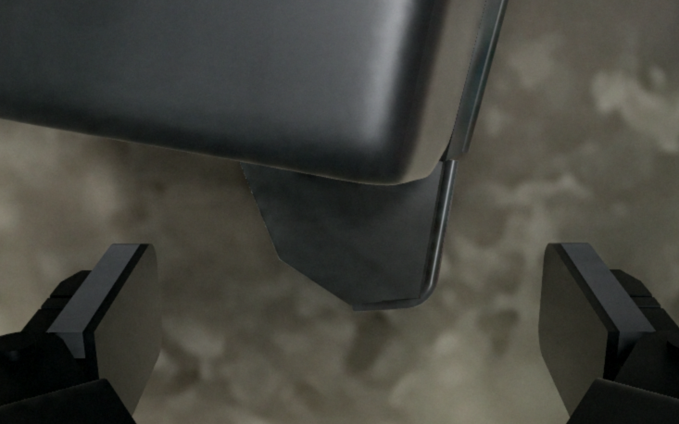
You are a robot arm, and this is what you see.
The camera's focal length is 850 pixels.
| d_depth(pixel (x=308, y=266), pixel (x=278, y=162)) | 0.10 m |
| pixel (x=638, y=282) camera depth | 0.14 m |
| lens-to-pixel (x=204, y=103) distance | 0.12 m |
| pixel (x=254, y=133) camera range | 0.12 m |
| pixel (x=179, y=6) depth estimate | 0.12 m |
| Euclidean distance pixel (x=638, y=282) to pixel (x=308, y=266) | 0.10 m |
